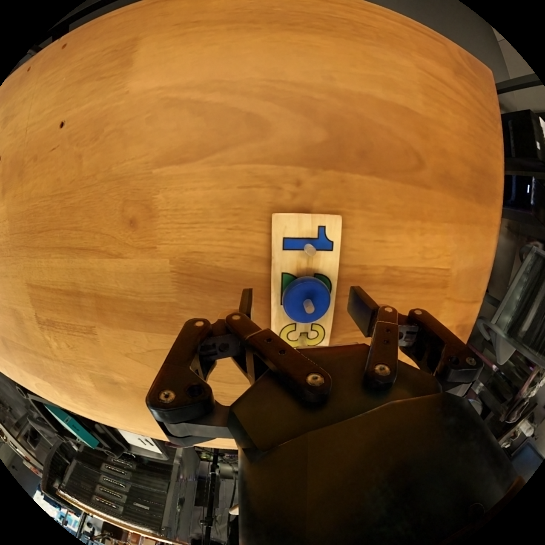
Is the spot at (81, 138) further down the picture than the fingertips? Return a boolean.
false
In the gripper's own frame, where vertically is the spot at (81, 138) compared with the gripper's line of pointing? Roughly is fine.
up: 15 centimeters
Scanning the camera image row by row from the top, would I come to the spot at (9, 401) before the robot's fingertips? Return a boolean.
false
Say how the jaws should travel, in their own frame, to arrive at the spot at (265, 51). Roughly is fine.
left: 3 centimeters, up: 20 centimeters, forward: 3 centimeters
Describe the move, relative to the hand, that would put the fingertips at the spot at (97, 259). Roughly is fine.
left: 19 centimeters, up: 3 centimeters, forward: 2 centimeters
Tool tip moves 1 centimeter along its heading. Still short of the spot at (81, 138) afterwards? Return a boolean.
true
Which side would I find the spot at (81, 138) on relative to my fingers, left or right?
left
